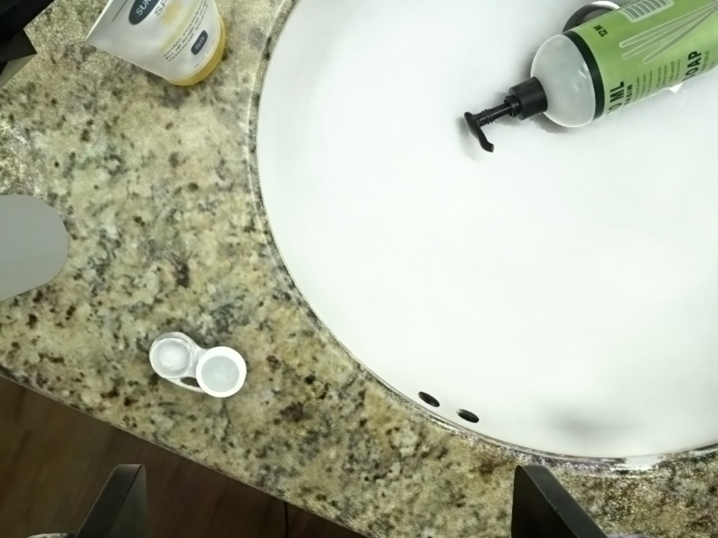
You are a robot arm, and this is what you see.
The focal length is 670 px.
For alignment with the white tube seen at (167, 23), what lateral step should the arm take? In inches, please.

Roughly 2.4 inches to the left for the white tube seen at (167, 23).

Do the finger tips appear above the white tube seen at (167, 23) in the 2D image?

No.

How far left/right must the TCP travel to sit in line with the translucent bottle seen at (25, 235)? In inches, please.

Probably 5.8 inches to the left.

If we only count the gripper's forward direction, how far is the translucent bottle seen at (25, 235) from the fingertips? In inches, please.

7.8 inches in the pointing direction.

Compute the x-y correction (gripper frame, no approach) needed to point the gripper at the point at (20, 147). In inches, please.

To center the point at (20, 147) on the tool axis, the gripper moves 6.7 inches to the left and 3.9 inches up.

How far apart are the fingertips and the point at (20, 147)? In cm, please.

It measures 32.5 centimeters.

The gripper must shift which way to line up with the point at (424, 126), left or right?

Pretty sure it's right.

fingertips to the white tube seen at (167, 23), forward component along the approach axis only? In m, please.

Around 0.145 meters to go.

